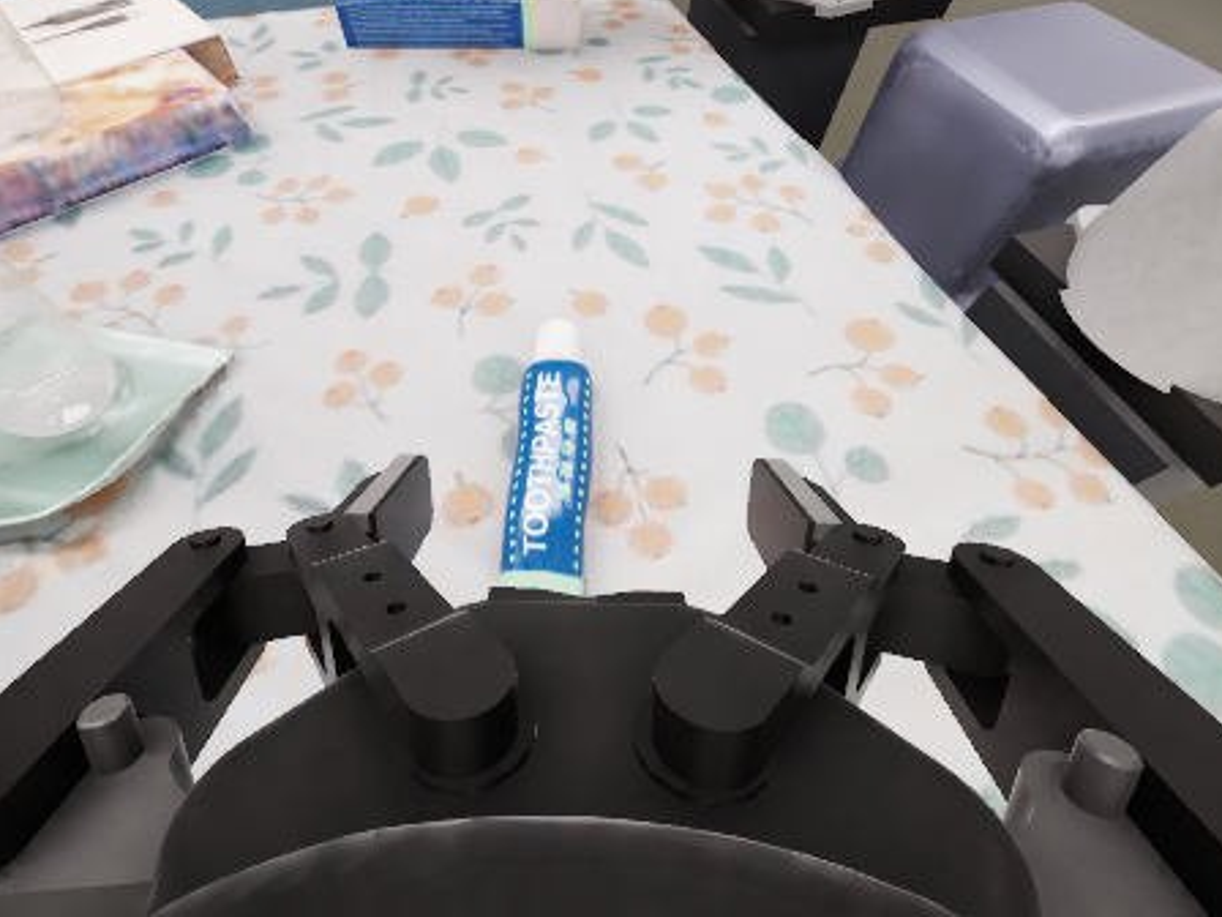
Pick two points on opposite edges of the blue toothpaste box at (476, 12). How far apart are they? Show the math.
True size ≈ 22.3 cm
Edges: (336, 12), (583, 12)
Size in the image = 583 - 336 = 247 px
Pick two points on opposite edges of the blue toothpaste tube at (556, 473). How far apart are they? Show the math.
True size ≈ 3.8 cm
Edges: (510, 469), (591, 476)
Size in the image = sqrt((591 - 510)^2 + (476 - 469)^2) = 81 px
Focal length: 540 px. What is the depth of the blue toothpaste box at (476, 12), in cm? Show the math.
Distance = focal length * true size / size in the image = 540 * 22.3 / 247 = 48.8 cm
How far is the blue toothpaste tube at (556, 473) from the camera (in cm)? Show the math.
Distance = focal length * true size / size in the image = 540 * 3.8 / 81 = 25.3 cm
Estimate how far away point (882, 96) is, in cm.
52.7
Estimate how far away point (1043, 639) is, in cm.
7.3
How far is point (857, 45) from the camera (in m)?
0.578
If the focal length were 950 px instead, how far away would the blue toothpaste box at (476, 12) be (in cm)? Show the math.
Distance = focal length * true size / size in the image = 950 * 22.3 / 247 = 85.8 cm
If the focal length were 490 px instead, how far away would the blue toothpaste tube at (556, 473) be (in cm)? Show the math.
Distance = focal length * true size / size in the image = 490 * 3.8 / 81 = 23.0 cm
